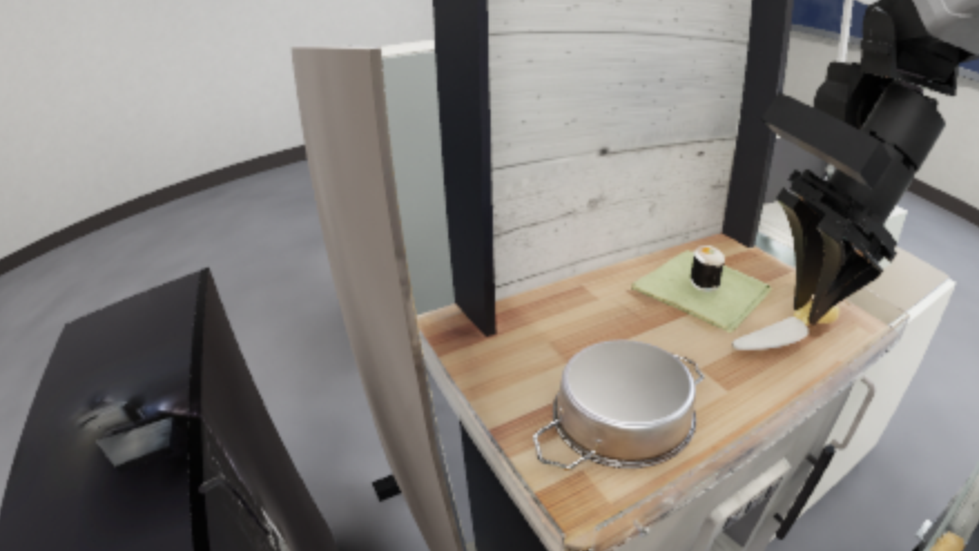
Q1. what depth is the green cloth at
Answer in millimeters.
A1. That's 459mm.

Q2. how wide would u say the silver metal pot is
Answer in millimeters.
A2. Best guess: 91mm.

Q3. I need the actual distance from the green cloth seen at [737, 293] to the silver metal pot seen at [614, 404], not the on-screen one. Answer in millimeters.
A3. It comes to 225mm.

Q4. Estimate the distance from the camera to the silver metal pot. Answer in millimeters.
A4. The silver metal pot sits about 302mm away.

